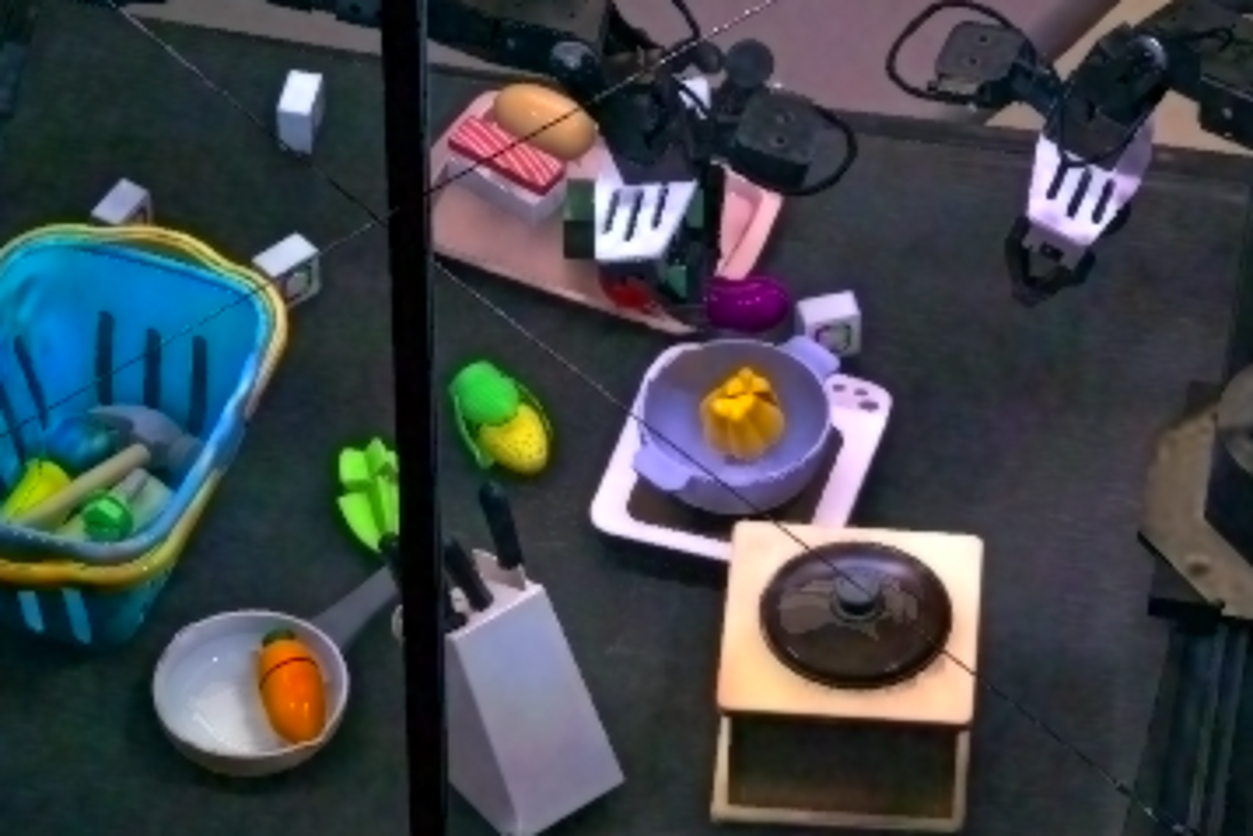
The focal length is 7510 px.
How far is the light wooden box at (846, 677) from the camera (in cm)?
450.6
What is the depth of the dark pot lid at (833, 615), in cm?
444.3
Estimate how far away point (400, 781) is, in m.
4.509
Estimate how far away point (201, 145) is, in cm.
484.5
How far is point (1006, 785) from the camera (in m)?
4.534
